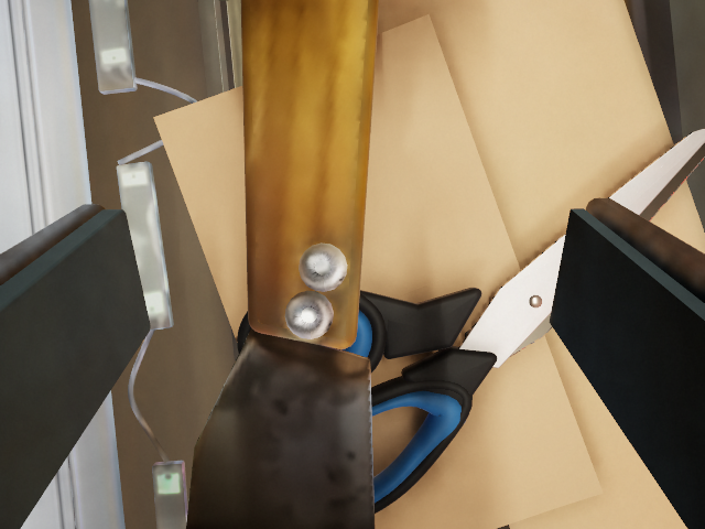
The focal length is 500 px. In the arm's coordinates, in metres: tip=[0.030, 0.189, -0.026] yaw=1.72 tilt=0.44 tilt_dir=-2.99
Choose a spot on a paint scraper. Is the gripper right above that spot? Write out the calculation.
Paint scraper: at (308, 120)
Where the gripper would land: (349, 266)
Gap right in the picture ≈ -0.010 m
Gap up in the picture ≈ 0.037 m
Picture right, in the arm's axes = (cos(yaw), sin(yaw)) = (cos(1.72), sin(1.72)) = (-0.149, 0.989)
Picture up, in the arm's axes = (-sin(yaw), cos(yaw)) = (-0.989, -0.149)
Move = gap right · picture right + gap up · picture up = -0.010 · (-0.149, 0.989) + 0.037 · (-0.989, -0.149) = (-0.035, -0.015) m
Goal = tip + move = (0.030, 0.189) + (-0.035, -0.015) = (-0.005, 0.174) m
Distance to move = √((-0.035)² + (-0.015)²) = 0.038 m
Lined up (within 0.02 m)? 0.038 ≥ 0.02, so no
